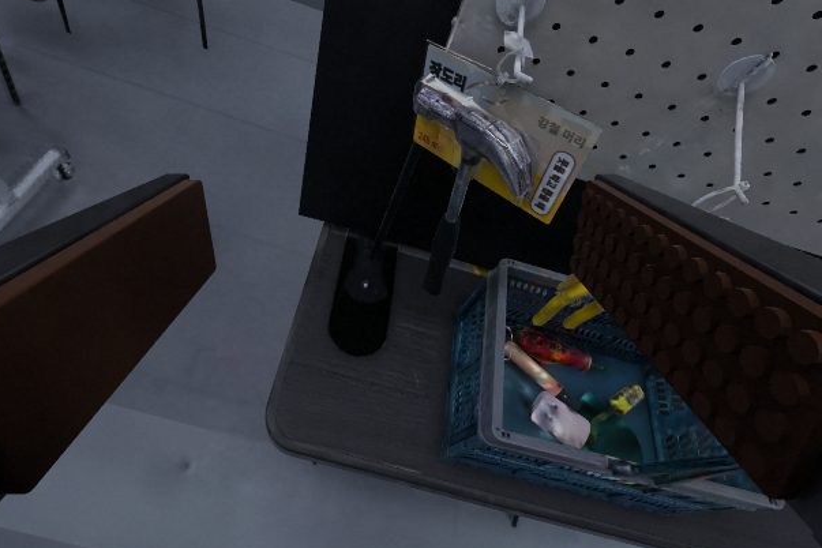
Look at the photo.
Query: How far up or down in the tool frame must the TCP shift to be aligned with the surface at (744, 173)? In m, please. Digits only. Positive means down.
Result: 0.060
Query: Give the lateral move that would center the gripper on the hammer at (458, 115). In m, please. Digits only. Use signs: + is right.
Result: 0.049
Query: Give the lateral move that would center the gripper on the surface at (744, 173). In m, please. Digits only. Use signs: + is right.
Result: 0.313
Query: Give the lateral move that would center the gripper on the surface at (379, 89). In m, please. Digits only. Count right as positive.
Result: -0.010
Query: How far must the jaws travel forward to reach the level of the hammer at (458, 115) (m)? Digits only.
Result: 0.223
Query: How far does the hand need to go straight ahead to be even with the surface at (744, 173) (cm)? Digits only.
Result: 27.9
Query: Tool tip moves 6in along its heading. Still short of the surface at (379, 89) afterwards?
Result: Yes.
